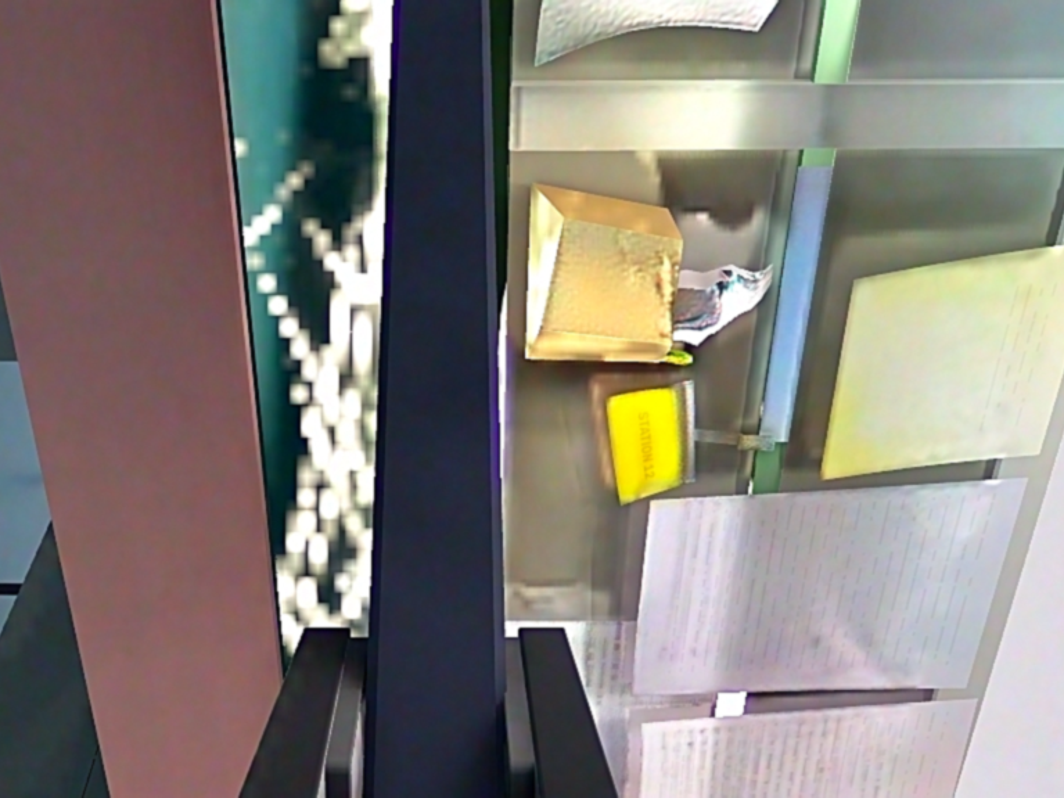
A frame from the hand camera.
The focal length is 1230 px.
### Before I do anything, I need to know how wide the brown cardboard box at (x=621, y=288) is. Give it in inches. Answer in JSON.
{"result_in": 4.2}

